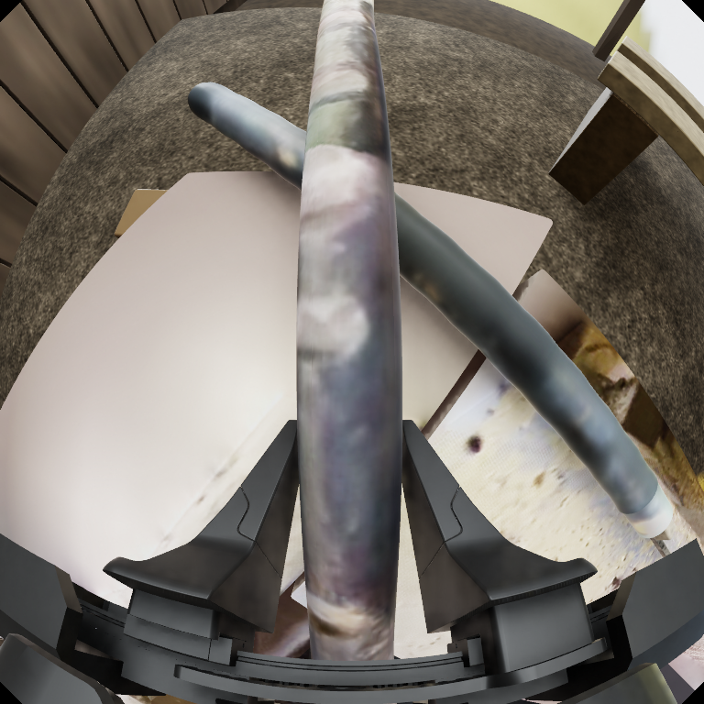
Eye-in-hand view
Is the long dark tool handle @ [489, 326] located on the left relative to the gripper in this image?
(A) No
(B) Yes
(A)

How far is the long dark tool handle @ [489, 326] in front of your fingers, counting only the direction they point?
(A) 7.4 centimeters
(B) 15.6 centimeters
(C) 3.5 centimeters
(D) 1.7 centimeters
(A)

